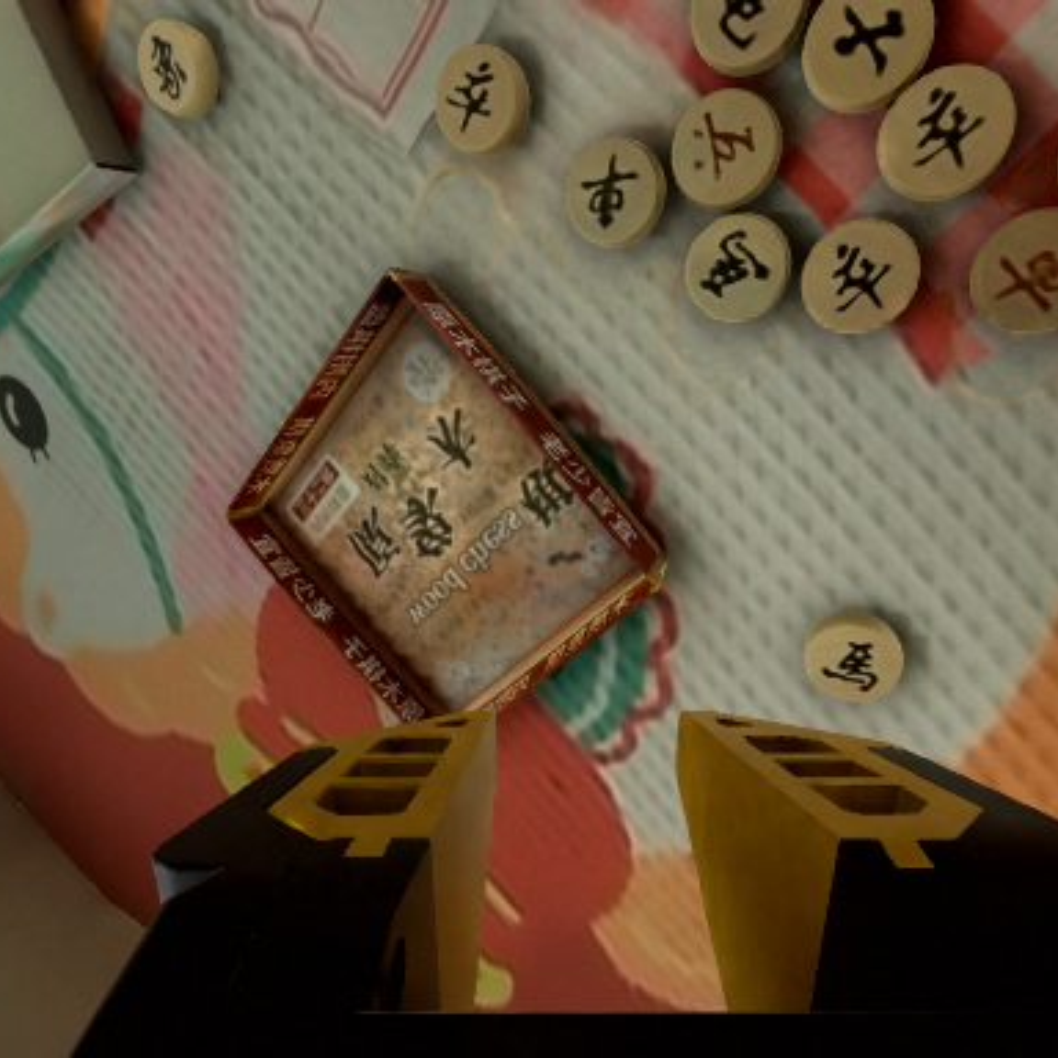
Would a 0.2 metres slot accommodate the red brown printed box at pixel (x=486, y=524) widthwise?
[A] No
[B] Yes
B
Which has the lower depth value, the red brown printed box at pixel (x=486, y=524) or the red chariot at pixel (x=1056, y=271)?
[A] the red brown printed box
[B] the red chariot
B
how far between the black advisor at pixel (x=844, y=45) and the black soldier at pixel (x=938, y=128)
0.028 metres
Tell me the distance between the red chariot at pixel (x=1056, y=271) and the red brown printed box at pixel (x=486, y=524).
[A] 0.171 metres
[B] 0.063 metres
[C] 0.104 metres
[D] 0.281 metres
A
